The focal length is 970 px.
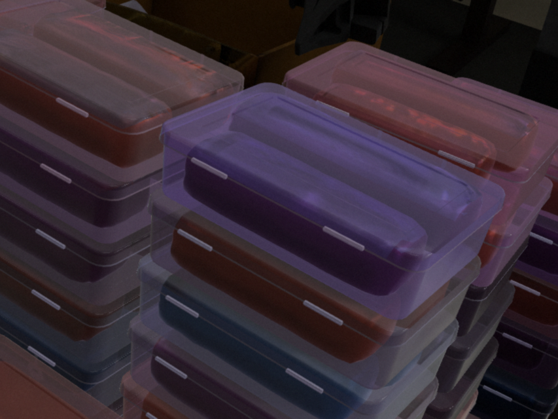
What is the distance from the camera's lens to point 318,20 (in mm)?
885

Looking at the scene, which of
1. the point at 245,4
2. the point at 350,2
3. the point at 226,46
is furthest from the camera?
the point at 245,4

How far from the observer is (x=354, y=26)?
3.052 feet

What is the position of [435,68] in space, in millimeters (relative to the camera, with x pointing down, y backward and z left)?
(-401, -2741, -445)

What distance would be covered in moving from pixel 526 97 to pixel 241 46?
0.724 metres

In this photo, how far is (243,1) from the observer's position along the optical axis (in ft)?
5.917

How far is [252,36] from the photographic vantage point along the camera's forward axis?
1824 mm

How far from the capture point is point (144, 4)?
1876 millimetres

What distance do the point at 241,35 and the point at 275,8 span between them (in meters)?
0.095

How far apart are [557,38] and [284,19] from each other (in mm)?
669

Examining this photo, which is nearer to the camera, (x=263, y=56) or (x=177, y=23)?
(x=263, y=56)

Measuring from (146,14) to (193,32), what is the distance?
0.077 metres

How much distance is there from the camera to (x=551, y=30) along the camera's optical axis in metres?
1.215

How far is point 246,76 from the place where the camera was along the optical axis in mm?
1349

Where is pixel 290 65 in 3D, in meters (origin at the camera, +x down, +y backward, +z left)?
(-0.213, -1.426, -0.017)

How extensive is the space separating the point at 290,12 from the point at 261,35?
0.270 ft

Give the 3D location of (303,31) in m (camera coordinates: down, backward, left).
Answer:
(-0.162, -0.879, -0.022)

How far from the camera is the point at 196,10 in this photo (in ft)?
6.082

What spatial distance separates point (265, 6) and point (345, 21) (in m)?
0.888

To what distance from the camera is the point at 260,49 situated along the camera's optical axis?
1826 mm

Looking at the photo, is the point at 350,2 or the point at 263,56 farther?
the point at 263,56

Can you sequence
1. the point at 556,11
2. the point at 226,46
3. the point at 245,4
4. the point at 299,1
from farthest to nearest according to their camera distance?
the point at 245,4, the point at 226,46, the point at 556,11, the point at 299,1

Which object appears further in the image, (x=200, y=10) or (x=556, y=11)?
(x=200, y=10)
